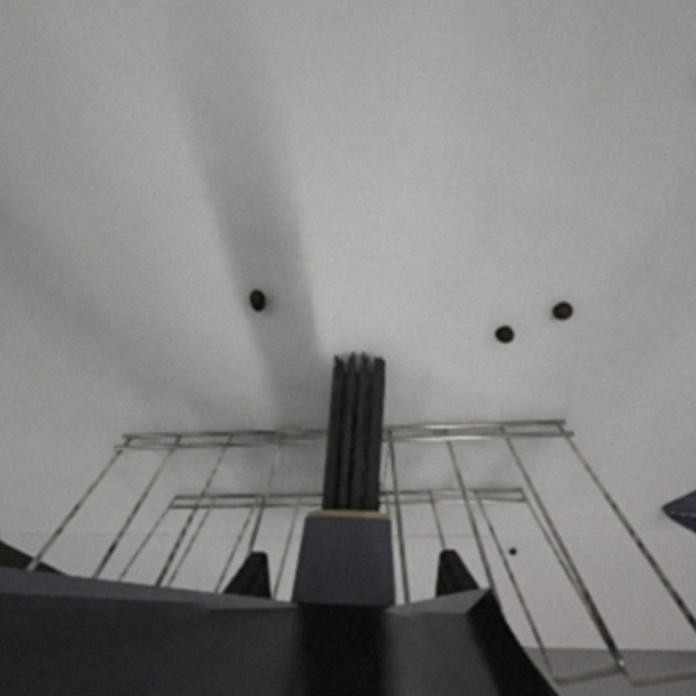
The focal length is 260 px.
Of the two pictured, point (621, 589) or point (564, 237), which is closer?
point (564, 237)

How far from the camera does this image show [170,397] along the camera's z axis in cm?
16.7

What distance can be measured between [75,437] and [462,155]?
0.955ft

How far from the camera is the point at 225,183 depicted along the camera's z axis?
105mm

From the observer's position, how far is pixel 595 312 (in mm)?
118

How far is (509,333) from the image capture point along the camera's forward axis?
0.399ft

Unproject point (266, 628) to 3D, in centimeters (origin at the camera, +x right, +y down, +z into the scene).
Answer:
(-1.4, 5.0, 4.3)

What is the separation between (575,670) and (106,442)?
39.66 inches

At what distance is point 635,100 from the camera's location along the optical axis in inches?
3.23

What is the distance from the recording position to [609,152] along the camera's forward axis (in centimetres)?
8.9

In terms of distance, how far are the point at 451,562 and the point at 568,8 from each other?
0.544 feet

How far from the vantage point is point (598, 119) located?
0.085 meters

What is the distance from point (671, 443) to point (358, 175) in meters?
0.267

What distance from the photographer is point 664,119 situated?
83mm

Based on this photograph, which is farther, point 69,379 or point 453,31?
point 69,379

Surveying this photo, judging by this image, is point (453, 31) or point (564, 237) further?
point (564, 237)

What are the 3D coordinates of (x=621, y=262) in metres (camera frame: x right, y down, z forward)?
(0.121, -0.037, 0.106)
